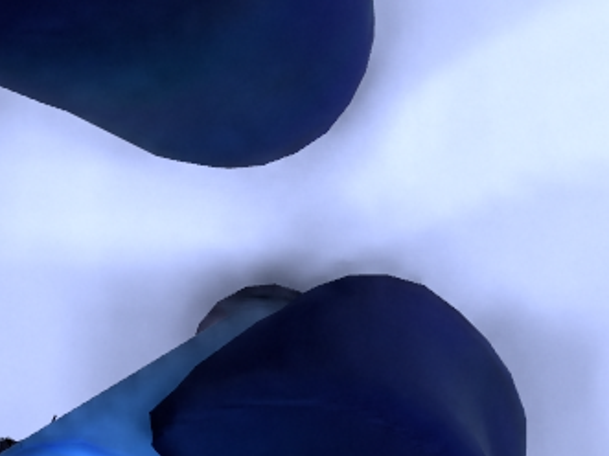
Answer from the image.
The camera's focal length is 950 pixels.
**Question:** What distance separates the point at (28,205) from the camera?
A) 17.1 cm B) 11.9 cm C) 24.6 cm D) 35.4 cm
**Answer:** A

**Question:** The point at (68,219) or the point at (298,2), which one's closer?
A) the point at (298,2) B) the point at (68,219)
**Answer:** A

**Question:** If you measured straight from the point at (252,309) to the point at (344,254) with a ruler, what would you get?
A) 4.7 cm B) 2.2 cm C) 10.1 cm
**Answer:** B

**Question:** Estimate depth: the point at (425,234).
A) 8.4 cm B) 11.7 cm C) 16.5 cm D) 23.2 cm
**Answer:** C

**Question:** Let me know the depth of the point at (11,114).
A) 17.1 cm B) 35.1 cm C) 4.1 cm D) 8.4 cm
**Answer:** A

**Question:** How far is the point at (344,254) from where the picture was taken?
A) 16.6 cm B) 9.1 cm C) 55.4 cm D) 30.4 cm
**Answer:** A

